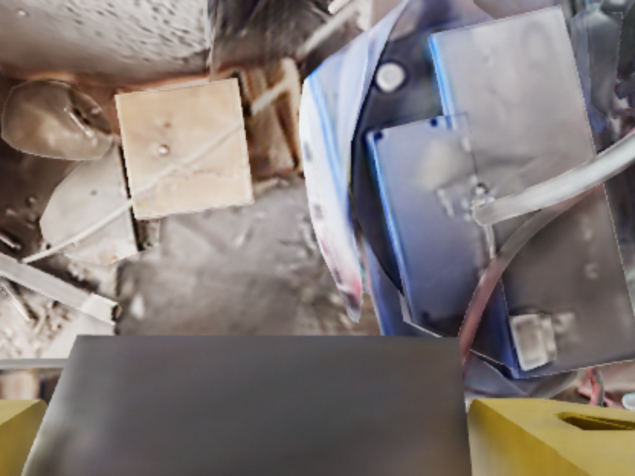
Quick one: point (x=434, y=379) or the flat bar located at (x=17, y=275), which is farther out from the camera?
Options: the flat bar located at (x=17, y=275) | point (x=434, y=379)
the flat bar located at (x=17, y=275)
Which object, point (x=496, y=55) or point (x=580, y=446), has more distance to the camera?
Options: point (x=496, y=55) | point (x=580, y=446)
point (x=496, y=55)
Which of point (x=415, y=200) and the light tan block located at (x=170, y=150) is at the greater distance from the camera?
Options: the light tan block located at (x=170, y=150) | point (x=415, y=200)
the light tan block located at (x=170, y=150)
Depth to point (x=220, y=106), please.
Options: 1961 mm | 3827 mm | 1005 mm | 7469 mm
1005 mm
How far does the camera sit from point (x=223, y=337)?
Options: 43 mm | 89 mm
89 mm
